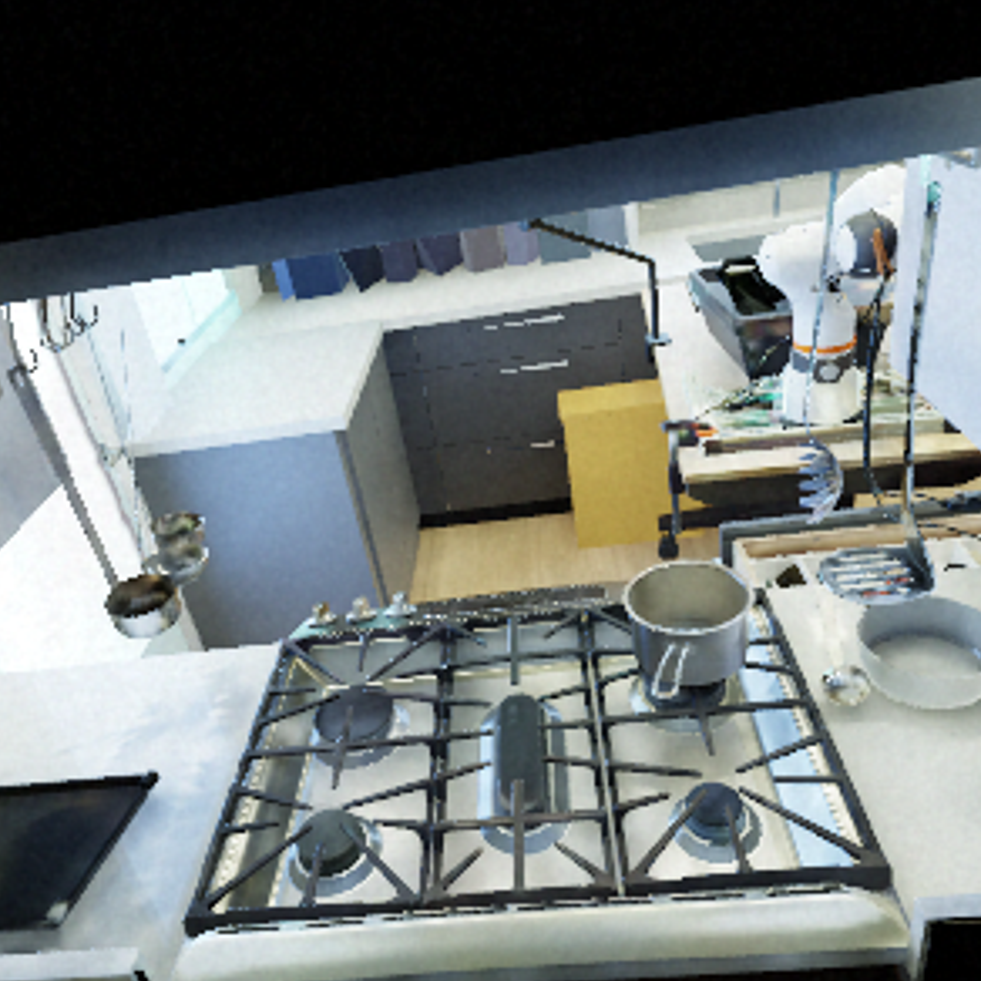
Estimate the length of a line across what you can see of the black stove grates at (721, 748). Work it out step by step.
Physical size ≈ 27.4 cm
Opposite edges: (604, 765), (829, 734)
Apparent size = √((829 - 604)² + (765 - 734)²) = 227 px
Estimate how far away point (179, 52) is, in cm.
44.5
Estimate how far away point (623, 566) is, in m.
3.095
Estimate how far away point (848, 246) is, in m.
1.326
